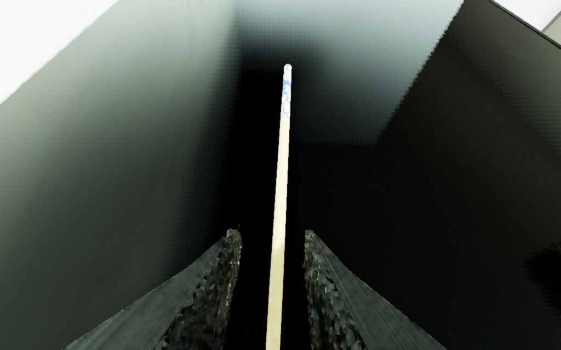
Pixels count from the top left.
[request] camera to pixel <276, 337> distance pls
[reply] 0.083 m.
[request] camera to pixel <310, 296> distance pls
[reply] 0.084 m.
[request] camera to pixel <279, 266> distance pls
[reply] 0.097 m.
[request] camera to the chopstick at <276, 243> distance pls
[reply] 0.103 m.
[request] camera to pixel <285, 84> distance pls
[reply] 0.175 m.
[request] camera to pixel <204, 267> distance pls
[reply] 0.063 m.
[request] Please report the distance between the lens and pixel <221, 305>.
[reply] 0.076 m.
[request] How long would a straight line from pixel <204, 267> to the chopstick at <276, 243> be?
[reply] 0.046 m.
